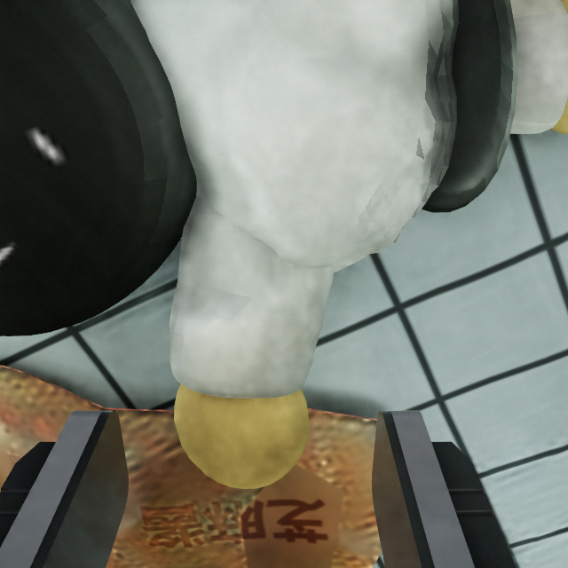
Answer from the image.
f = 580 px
whats the distance to the surface at (200, 220) from the gripper fingers
A. 9.2 centimetres
B. 4.4 centimetres
C. 2.1 centimetres
B

how far forward must the claw go to be level with the surface at (264, 561)
A. 10.4 centimetres
B. 6.1 centimetres
B

Please tell me how far I should go up or down in the gripper frame to center on the surface at (264, 561).
A. up by 10.5 centimetres
B. down by 10.5 centimetres
B

With a tolerance of 1 centimetre, is the gripper pointed at the surface at (298, 290)?
A. Yes
B. No
B

